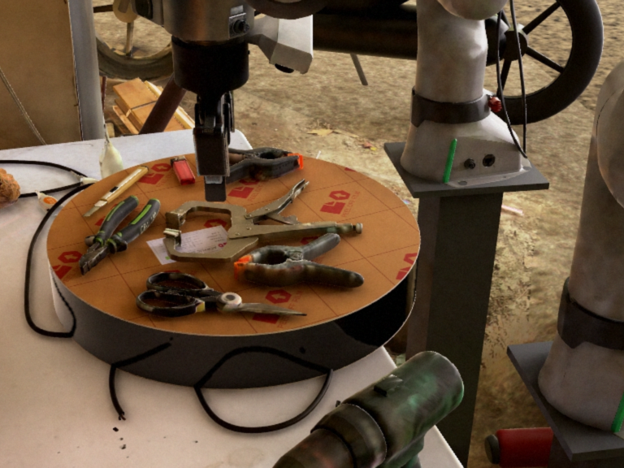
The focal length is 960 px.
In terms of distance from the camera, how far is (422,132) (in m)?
1.563

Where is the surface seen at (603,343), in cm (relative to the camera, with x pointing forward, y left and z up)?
(101.6, -30.7, -11.5)

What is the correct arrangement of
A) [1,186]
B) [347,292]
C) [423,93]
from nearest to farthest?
[347,292], [1,186], [423,93]

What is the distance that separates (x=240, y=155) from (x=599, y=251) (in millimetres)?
600

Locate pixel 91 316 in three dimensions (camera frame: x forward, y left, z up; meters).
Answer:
(1.114, 0.256, -0.096)

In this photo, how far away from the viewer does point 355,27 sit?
113.13 inches

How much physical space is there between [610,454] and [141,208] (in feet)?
2.214

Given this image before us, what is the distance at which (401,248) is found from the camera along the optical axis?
1.231 m

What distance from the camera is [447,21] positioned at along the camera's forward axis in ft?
4.964

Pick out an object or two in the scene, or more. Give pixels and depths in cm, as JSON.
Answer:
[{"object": "scissors", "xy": [198, 301], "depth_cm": 108.9}, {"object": "black power cord", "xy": [217, 420], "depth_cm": 104.3}, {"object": "black spring clamp", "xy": [288, 261], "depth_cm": 114.9}]

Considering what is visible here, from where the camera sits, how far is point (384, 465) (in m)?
0.745

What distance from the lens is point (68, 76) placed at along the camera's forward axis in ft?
5.513

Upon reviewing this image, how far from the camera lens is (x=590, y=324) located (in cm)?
101.6

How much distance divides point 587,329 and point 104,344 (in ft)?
1.782

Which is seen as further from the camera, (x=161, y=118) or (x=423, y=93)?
(x=161, y=118)

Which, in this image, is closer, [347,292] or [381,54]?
[347,292]

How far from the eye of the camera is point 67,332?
46.31 inches

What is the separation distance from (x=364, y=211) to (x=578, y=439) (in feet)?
1.417
